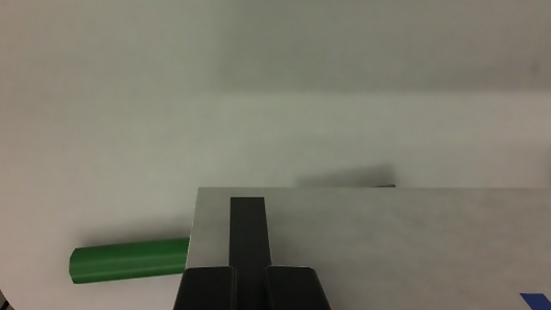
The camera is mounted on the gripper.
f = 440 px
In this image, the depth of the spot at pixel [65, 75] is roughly 0.150 m.
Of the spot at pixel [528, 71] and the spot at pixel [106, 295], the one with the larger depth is the spot at pixel [106, 295].
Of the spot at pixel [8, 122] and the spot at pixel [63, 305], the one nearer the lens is the spot at pixel [8, 122].
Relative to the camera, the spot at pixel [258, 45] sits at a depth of 0.152 m.
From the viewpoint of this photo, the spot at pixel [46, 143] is 0.161 m away.
